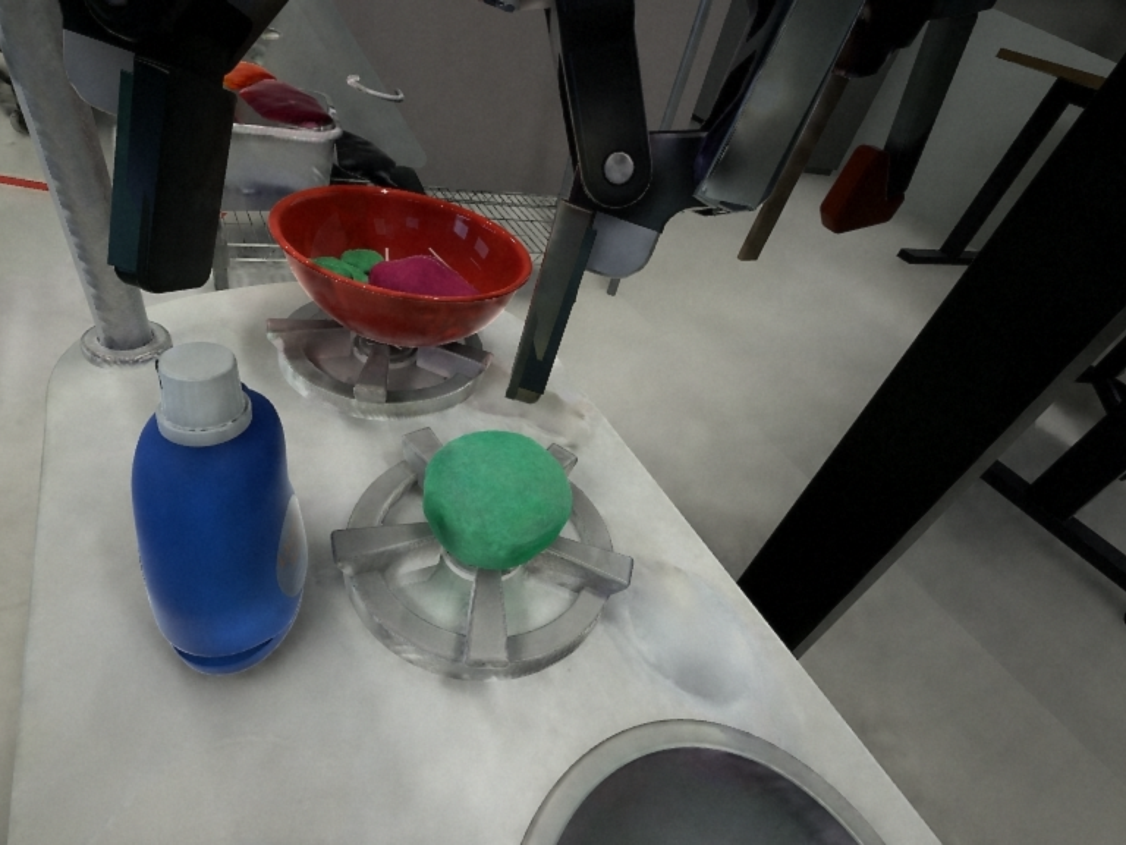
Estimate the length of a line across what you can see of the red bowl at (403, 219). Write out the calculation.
Actual span ~ 13.5 cm
Edges: (273, 236), (513, 296)
Span in pixels = sqrt((513 - 273)**2 + (296 - 236)**2) = 247 px
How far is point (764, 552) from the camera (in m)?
0.56
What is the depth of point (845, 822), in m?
0.24
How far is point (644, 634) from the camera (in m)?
0.28
